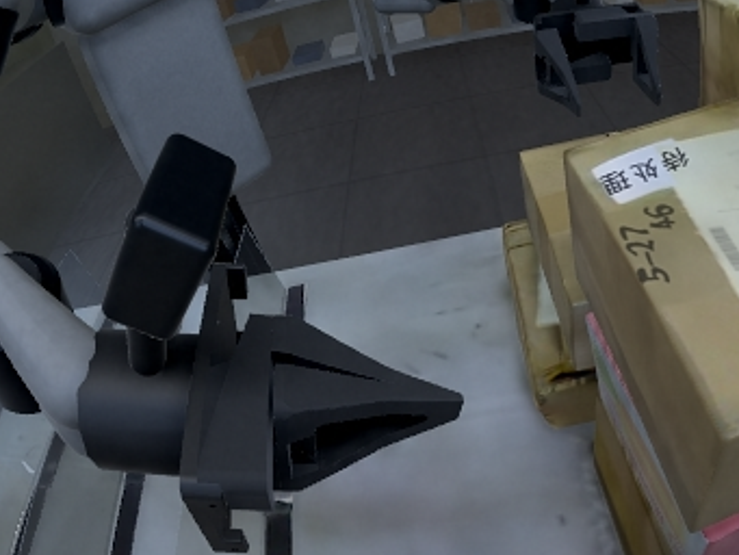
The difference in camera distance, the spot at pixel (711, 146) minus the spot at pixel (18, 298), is 7.8 cm.
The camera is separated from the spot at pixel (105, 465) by 19.1 cm.
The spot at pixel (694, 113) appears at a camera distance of 29.1 cm.
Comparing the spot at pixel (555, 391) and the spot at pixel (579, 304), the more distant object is the spot at pixel (555, 391).
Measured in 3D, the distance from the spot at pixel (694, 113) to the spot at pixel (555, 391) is 27.9 cm.
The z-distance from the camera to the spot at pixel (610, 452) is 42.0 cm.
